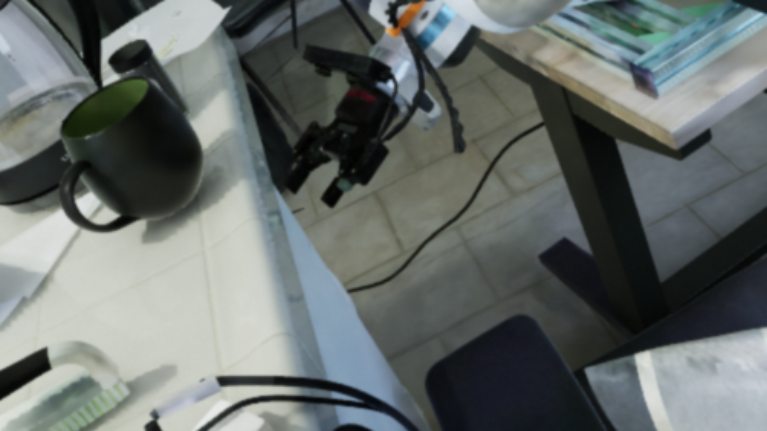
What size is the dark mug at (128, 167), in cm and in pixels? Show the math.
Real size ≈ 12.8 cm
Edges: (106, 85), (143, 219)
Apparent size = sqrt((143 - 106)^2 + (219 - 85)^2) = 139 px
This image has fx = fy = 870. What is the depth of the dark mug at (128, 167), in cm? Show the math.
Distance from the camera = focal length * real size / apparent size = 870 * 12.8 / 139 = 80.1 cm
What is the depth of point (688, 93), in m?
0.987
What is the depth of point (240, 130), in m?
0.868
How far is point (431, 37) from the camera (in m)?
1.096
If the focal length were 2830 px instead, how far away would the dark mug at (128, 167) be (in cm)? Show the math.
Distance from the camera = focal length * real size / apparent size = 2830 * 12.8 / 139 = 260.6 cm
